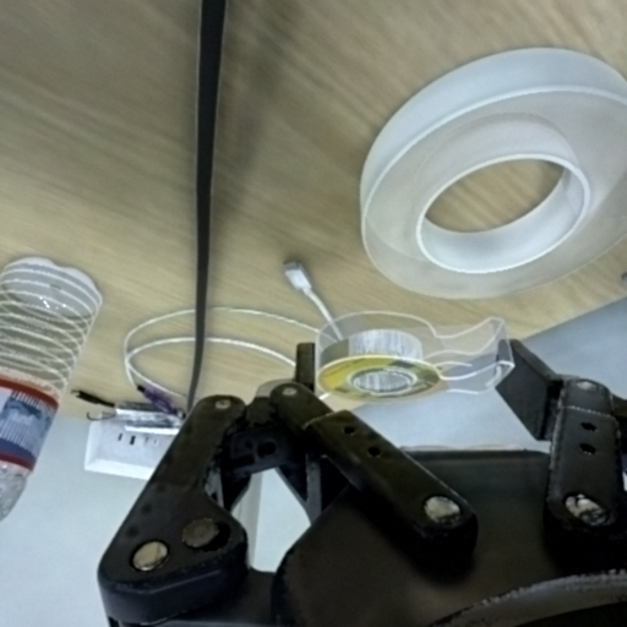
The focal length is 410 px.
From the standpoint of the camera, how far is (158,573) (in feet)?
0.213

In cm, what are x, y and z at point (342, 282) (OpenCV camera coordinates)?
(2.0, -2.2, 28.7)

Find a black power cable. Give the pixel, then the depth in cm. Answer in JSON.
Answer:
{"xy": [211, 44], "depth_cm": 13.9}

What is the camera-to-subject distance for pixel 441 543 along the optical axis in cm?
6.6

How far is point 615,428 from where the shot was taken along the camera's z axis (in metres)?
0.092

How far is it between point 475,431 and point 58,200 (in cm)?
37.1

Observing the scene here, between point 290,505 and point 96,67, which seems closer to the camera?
point 96,67

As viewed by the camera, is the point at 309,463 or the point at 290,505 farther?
the point at 290,505

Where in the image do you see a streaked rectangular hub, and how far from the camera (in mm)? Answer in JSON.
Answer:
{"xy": [151, 410], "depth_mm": 504}

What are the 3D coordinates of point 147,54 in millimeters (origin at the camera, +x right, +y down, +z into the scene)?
(-67, -105, 166)

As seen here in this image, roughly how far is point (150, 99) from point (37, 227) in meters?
0.128

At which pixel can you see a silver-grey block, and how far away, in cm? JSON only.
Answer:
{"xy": [175, 420], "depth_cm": 50.9}

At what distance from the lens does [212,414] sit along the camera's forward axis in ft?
0.352

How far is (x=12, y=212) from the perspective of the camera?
0.799 feet

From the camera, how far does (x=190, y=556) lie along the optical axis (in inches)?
2.67

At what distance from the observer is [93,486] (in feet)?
1.949

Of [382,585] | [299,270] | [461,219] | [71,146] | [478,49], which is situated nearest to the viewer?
[382,585]

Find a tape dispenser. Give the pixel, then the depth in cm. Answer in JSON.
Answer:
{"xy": [369, 343], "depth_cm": 15.7}

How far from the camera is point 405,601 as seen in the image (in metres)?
0.062

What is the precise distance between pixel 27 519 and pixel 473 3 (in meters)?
0.697

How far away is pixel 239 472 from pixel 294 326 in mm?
228
